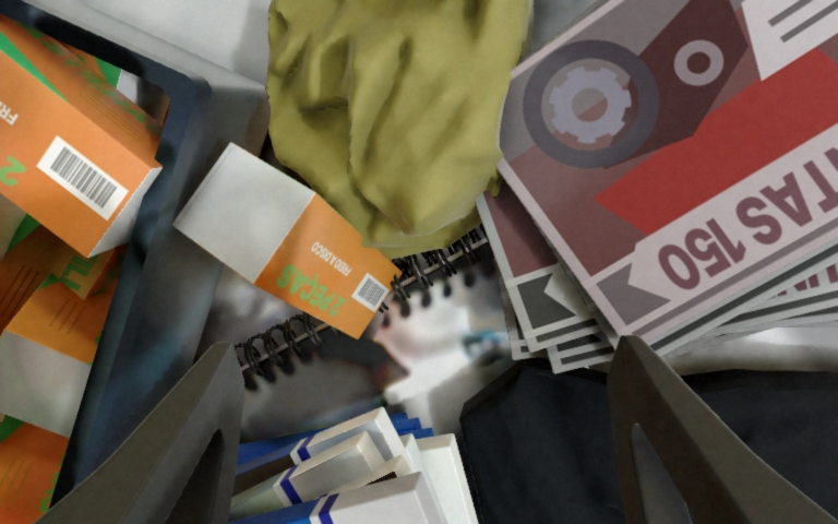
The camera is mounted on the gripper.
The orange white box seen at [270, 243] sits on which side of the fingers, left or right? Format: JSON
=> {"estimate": "left"}
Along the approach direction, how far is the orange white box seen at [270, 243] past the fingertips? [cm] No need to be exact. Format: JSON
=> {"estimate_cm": 11}
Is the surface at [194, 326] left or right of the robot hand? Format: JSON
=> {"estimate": "left"}
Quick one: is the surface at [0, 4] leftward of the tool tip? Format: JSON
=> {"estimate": true}
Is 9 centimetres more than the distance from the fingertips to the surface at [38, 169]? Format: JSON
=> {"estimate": false}
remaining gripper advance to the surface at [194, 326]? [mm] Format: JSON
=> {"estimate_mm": 167}
